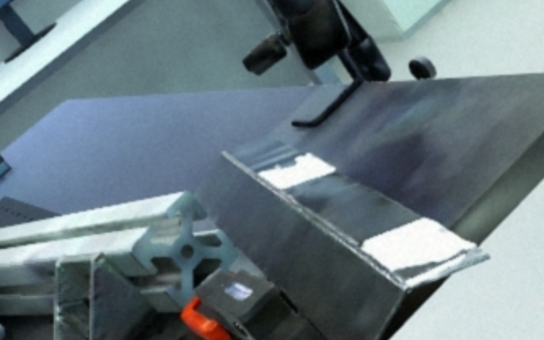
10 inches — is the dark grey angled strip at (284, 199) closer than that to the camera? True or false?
false
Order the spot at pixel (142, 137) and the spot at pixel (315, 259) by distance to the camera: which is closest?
the spot at pixel (315, 259)
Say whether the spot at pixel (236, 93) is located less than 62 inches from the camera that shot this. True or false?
true
